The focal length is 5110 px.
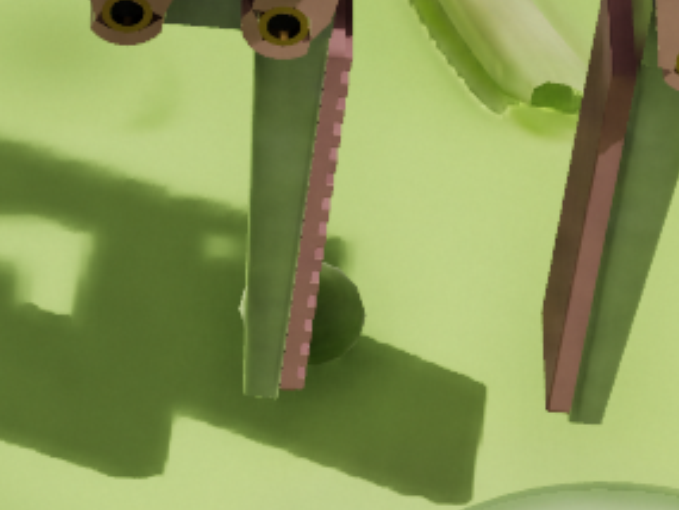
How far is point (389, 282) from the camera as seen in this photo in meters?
0.685

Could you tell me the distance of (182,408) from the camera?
2.191 ft

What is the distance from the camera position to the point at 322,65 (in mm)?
607

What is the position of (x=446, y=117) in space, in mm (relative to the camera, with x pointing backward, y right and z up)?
(-703, 15, 19)

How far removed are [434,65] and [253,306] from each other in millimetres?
86

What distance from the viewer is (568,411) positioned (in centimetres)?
64.6

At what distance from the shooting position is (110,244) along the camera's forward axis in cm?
68.4

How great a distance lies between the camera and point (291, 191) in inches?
24.41

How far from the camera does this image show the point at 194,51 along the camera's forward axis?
0.706m

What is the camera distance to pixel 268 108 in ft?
2.005

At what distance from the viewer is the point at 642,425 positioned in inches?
26.55

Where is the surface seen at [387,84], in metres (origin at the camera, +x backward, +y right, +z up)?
(-0.706, 0.007, 0.024)

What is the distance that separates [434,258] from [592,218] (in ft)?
0.219

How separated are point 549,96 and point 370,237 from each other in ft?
0.121

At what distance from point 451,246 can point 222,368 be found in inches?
1.51

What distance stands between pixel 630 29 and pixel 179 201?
9.5 cm

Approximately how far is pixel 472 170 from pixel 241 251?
0.036m

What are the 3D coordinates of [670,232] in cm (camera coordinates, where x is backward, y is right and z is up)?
(-69.5, 4.5, 0.3)
